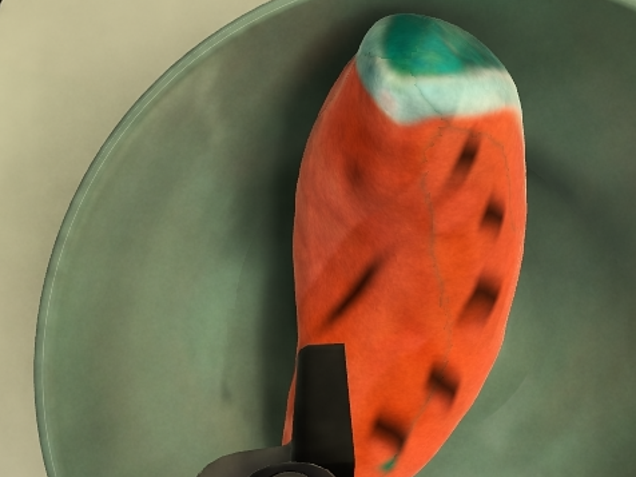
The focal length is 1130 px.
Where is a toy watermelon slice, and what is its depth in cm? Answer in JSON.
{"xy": [421, 95], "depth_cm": 20.3}
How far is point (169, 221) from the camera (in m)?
0.257
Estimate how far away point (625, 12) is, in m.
0.217
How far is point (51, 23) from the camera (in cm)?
30.1
